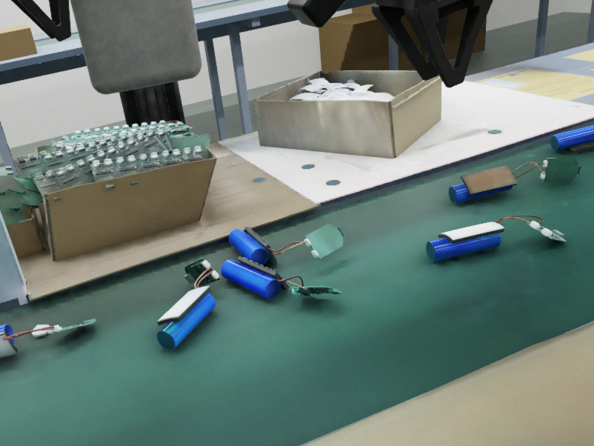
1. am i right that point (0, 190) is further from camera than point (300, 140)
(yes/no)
No
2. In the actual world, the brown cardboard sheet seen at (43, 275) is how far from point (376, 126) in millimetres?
Just about 462 mm.
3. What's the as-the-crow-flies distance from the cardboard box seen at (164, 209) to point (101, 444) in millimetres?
It comes to 329 mm.
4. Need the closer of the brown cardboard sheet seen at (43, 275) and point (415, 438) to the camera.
Point (415, 438) is closer.
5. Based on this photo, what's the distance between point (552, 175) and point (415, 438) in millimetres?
About 452 mm, straight-line.
